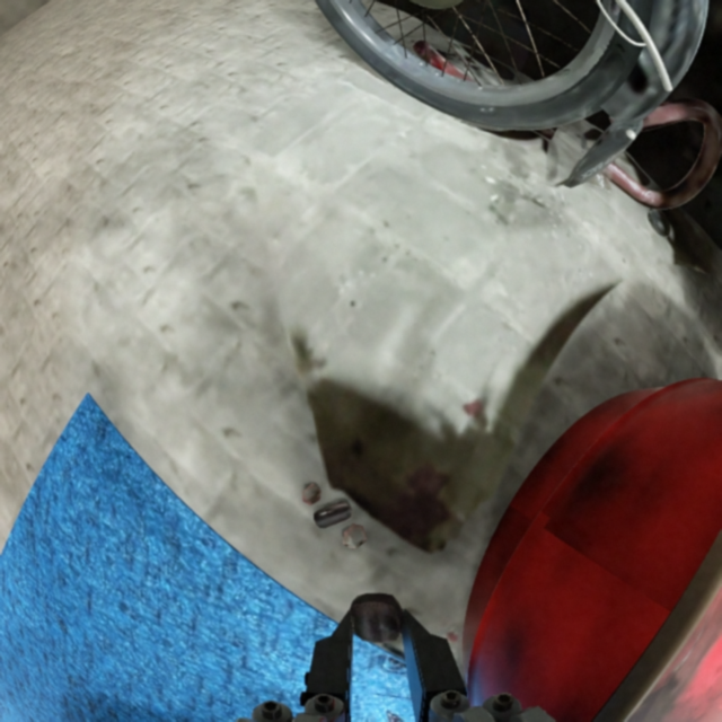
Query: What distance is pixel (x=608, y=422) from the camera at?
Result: 319 millimeters, roughly.
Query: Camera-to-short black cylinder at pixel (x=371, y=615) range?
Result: The short black cylinder at pixel (x=371, y=615) sits about 113 millimeters away.
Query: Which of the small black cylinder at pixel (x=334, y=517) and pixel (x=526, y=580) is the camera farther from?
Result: The small black cylinder at pixel (x=334, y=517), it's more distant.
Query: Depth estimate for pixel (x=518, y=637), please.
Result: Maybe 211 millimeters.
